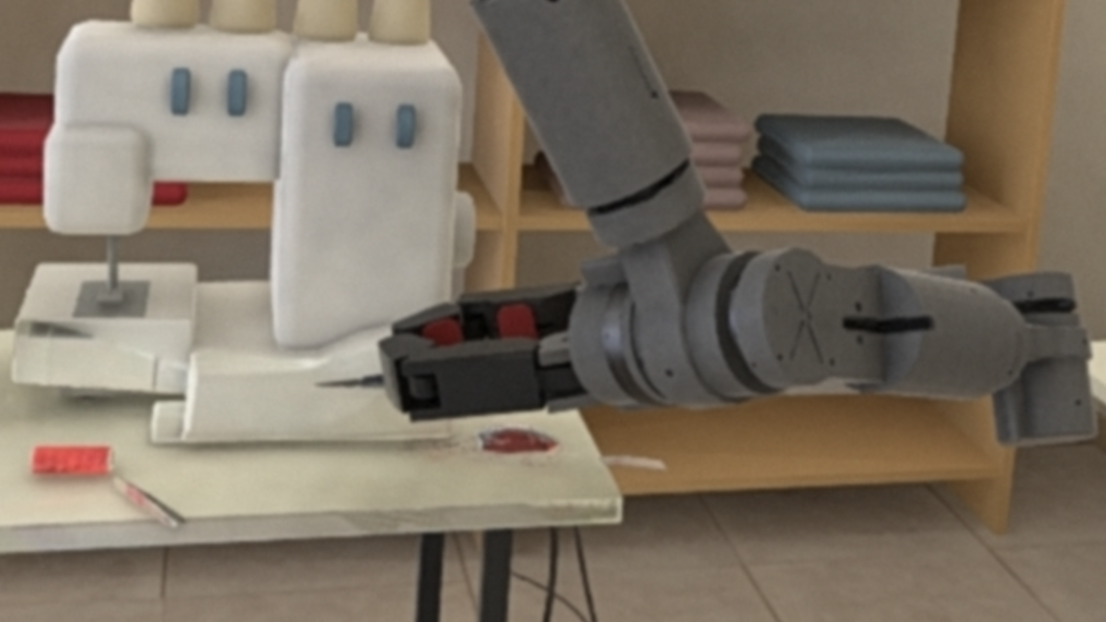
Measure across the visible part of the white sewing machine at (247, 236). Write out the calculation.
Physical span: about 31.8 cm
Edge pixels: (48, 226), (472, 248)
Apparent span = sqrt((472 - 48)^2 + (248 - 226)^2) = 425 px
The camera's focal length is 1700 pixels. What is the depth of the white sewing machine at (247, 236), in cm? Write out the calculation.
Distance from the camera = focal length * physical span / apparent span = 1700 * 31.8 / 425 = 127.2 cm
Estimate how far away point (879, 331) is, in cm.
100.9
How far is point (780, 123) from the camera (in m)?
3.02
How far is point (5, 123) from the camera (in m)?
2.48
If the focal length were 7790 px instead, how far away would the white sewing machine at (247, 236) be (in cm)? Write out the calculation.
Distance from the camera = focal length * physical span / apparent span = 7790 * 31.8 / 425 = 582.9 cm
